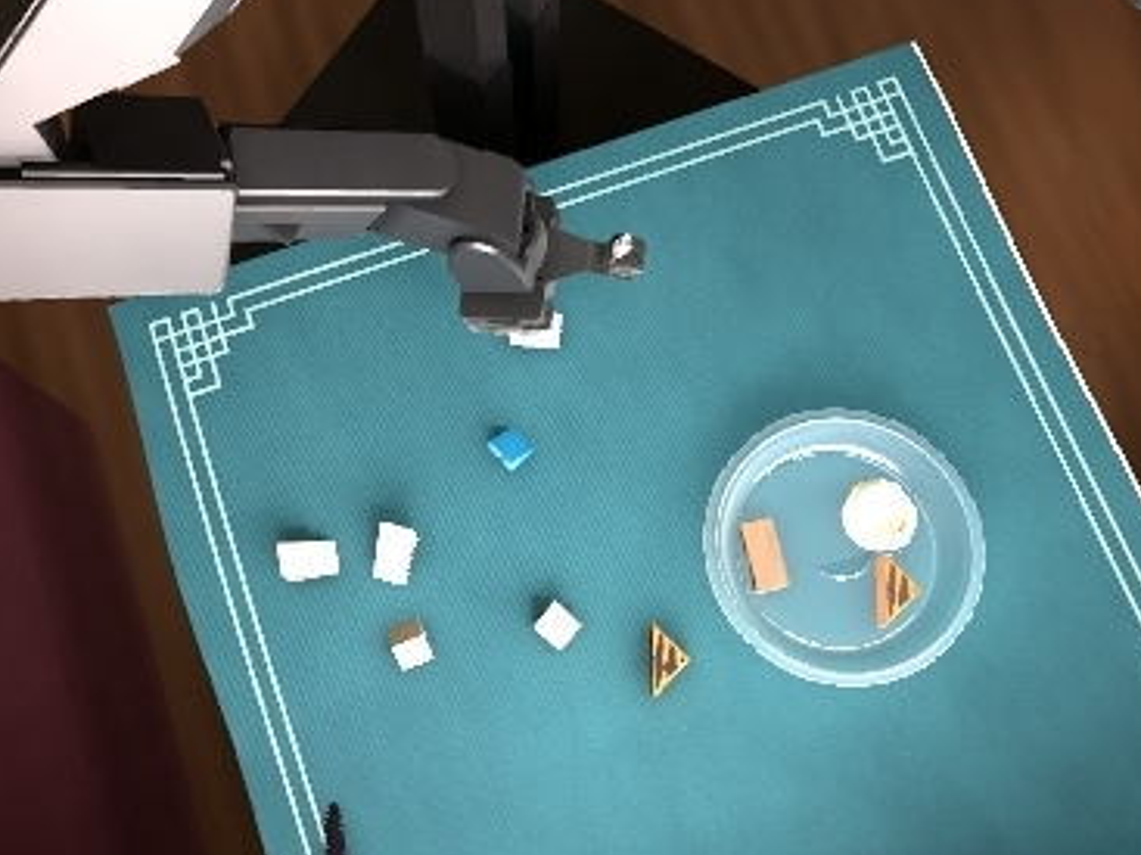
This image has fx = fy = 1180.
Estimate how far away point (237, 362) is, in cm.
106.6
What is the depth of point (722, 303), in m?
1.076
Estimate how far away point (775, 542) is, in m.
0.999
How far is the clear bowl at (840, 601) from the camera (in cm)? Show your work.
Actual size ≈ 23.1 cm
Edges: (780, 420), (907, 674)
Size in the image = √((907 - 780)² + (674 - 420)²) = 284 px
Depth = focal length × actual size / size in the image = 1180 × 23.1 / 284 = 96.0 cm
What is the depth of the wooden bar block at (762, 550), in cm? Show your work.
Actual size ≈ 6.1 cm
Edges: (754, 519), (772, 590)
Size in the image = √((772 - 754)² + (590 - 519)²) = 73 px
Depth = focal length × actual size / size in the image = 1180 × 6.1 / 73 = 98.6 cm
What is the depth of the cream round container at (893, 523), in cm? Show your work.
Actual size ≈ 6.0 cm
Edges: (842, 514), (916, 514)
Size in the image = 916 - 842 = 74 px
Depth = focal length × actual size / size in the image = 1180 × 6.0 / 74 = 95.7 cm
